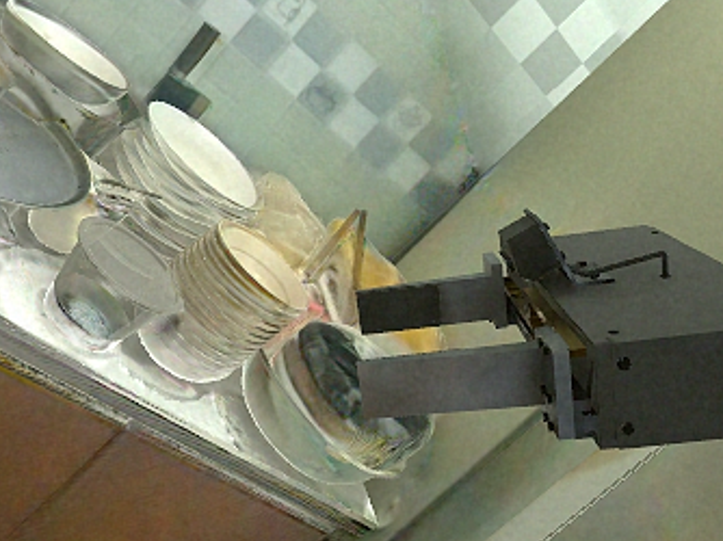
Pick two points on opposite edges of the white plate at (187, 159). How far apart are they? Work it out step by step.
Actual size: about 23.9 cm
Edges: (148, 106), (254, 211)
Apparent size = sqrt((254 - 148)^2 + (211 - 106)^2) = 149 px
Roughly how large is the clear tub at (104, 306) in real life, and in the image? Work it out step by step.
Actual size: about 16.5 cm
Edges: (45, 312), (155, 251)
Apparent size = sqrt((155 - 45)^2 + (312 - 251)^2) = 126 px
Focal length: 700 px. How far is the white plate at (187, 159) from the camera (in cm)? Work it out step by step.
Depth = focal length * actual size / apparent size = 700 * 23.9 / 149 = 112.3 cm
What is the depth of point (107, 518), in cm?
98.1
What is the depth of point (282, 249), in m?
1.162
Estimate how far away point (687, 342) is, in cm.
25.5
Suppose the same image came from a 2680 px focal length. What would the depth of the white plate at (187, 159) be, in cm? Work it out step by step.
Depth = focal length * actual size / apparent size = 2680 * 23.9 / 149 = 429.9 cm
